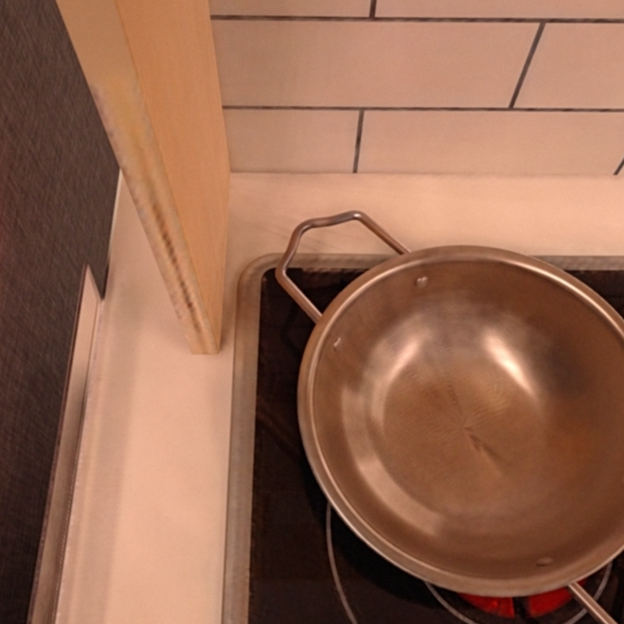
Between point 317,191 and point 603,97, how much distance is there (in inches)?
4.00

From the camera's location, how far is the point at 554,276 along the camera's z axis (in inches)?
8.47

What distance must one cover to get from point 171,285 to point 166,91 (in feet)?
0.203

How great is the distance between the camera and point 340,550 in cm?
21.0

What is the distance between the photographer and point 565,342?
223 millimetres

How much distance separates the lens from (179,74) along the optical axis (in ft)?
0.516

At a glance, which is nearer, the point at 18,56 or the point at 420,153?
the point at 420,153

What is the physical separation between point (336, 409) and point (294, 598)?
0.055m

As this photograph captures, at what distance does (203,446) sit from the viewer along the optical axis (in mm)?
226

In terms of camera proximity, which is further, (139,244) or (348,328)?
(139,244)

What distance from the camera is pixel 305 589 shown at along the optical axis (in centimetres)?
20.5

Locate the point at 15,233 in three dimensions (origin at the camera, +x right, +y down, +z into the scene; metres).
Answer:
(-0.156, -0.041, 0.379)

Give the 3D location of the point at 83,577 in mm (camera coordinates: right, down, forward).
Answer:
(-66, 77, 209)

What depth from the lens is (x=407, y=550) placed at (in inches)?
7.34

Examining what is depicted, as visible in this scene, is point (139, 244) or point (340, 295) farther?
point (139, 244)

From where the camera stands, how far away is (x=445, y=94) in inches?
9.19

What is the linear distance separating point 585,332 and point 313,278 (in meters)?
0.089
